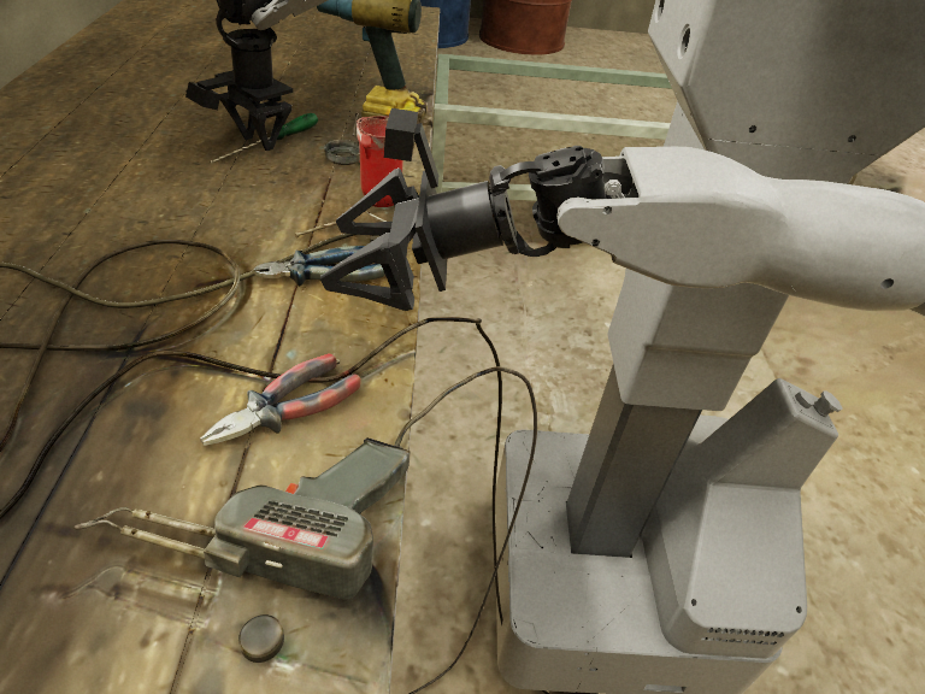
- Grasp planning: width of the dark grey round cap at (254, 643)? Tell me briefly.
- Looks like 1.3 inches.
